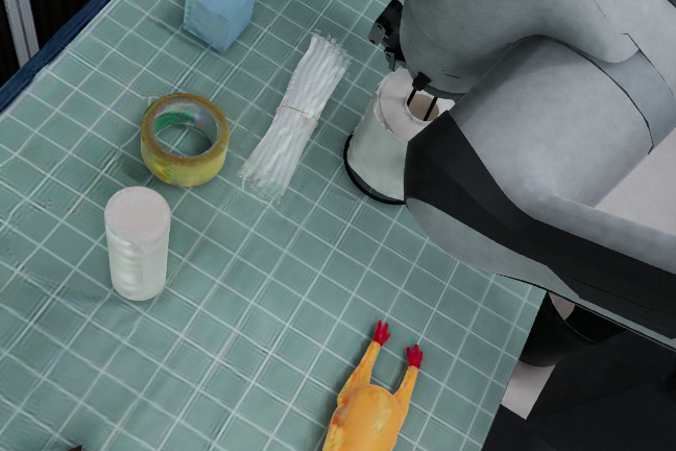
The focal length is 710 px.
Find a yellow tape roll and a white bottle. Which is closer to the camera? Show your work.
Yellow tape roll: pixel (176, 170), depth ≈ 82.7 cm
White bottle: pixel (130, 285), depth ≈ 74.6 cm
Comparison: 74.6 < 82.7
Answer: white bottle
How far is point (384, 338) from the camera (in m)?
0.808
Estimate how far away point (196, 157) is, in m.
0.828
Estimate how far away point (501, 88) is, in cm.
37.2
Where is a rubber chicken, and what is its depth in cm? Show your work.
Location: (363, 404)
Edge pixels: (345, 383), (409, 402)
Span in the image = √((409 - 345)² + (402 - 383)²) = 67 px
Actual span ≈ 7.5 cm
Depth = focal length · actual span / span in the image = 710 · 7.5 / 67 = 79.5 cm
